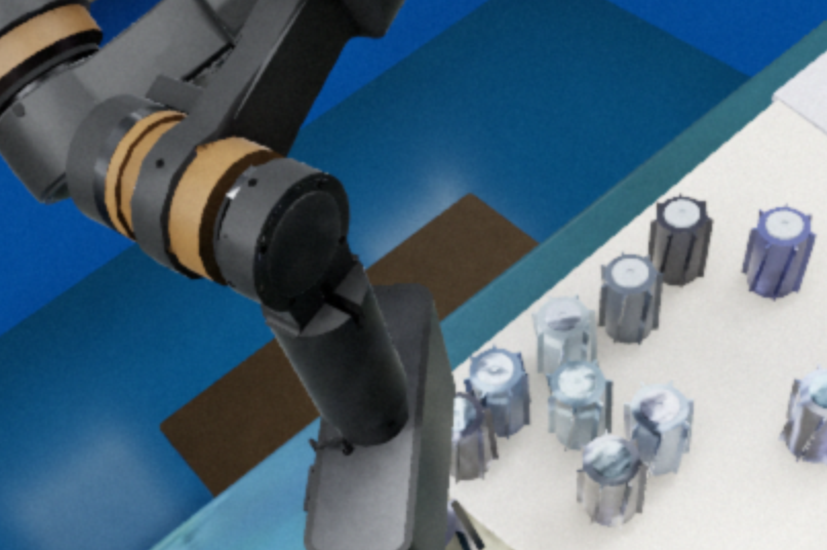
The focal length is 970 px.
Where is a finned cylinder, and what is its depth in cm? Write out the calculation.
Pixel: (770, 271)
Endpoints: (762, 297), (792, 207)
Apparent size = √((792 - 762)² + (297 - 207)²) = 95 px
Real size ≈ 7.8 cm
Depth = focal length · real size / apparent size = 970 · 7.8 / 95 = 79.6 cm
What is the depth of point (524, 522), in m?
0.726
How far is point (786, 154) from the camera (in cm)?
87.7
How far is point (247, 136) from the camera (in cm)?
34.5
